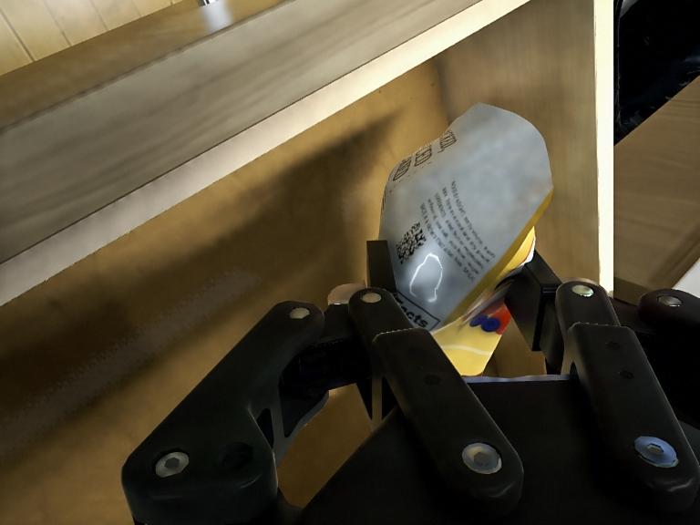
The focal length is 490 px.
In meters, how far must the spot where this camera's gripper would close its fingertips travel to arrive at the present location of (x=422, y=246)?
0.025

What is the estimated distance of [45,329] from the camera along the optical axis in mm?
192

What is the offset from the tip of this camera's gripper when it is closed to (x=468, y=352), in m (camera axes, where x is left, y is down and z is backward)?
(-0.012, 0.033, -0.013)

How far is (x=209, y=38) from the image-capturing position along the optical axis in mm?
93

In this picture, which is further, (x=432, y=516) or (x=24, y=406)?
(x=24, y=406)

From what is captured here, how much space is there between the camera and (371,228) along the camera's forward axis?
0.902 feet

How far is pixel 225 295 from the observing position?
234 millimetres

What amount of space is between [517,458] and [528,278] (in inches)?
3.05

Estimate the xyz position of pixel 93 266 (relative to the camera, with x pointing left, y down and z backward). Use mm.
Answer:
(101, 2, -195)

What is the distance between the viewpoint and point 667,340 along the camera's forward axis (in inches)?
4.52

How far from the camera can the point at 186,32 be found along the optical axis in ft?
0.357

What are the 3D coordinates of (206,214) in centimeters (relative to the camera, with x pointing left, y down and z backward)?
(6.3, -2.1, -21.6)

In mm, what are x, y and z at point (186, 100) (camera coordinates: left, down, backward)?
(31, -31, -94)

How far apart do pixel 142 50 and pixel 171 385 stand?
0.549ft

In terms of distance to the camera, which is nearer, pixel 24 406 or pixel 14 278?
pixel 14 278

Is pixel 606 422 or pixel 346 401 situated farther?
pixel 346 401

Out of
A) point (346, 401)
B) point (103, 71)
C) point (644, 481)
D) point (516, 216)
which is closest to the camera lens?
point (644, 481)

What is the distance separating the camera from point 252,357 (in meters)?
0.102

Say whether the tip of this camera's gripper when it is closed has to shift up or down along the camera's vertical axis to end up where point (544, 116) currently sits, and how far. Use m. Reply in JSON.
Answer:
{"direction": "up", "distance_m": 0.068}

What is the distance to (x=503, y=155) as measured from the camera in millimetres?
148

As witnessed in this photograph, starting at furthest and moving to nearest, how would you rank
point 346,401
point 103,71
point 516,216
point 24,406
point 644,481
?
point 346,401, point 24,406, point 516,216, point 103,71, point 644,481

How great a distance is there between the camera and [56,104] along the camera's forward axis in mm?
82

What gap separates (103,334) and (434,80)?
0.676 feet

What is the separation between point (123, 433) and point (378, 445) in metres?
0.185

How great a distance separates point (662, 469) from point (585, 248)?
20.7 centimetres

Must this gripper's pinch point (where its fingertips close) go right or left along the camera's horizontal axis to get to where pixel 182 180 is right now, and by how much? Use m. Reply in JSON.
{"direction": "left", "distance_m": 0.071}

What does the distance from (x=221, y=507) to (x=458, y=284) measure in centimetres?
9.2
